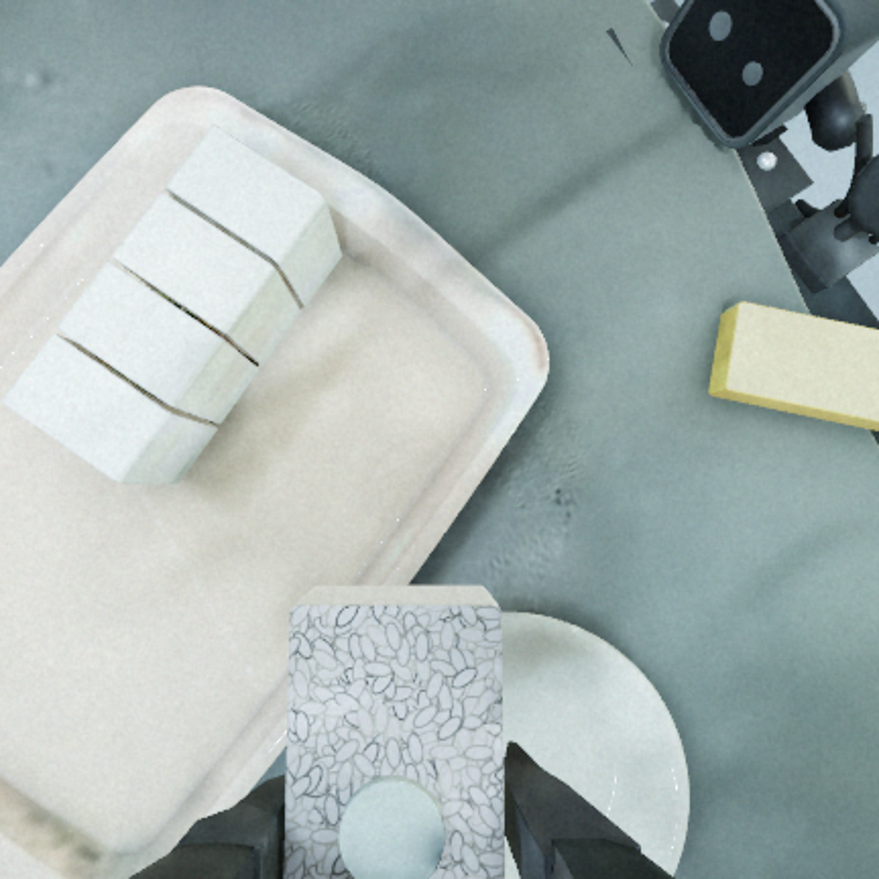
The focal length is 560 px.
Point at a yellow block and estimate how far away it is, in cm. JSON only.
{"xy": [837, 375], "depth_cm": 17.1}
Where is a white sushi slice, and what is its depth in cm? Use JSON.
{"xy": [216, 178], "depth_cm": 14.4}
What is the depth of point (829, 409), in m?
0.17
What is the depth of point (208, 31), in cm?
19.1
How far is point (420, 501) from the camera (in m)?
0.17
